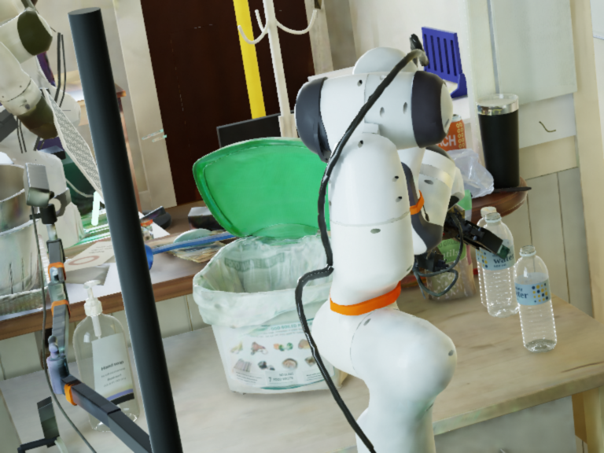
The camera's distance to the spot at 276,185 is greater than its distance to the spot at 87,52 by 113 cm.
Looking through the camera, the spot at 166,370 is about 162 cm away.
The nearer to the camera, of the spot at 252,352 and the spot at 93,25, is the spot at 93,25.
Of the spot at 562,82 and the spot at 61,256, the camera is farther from the spot at 562,82.
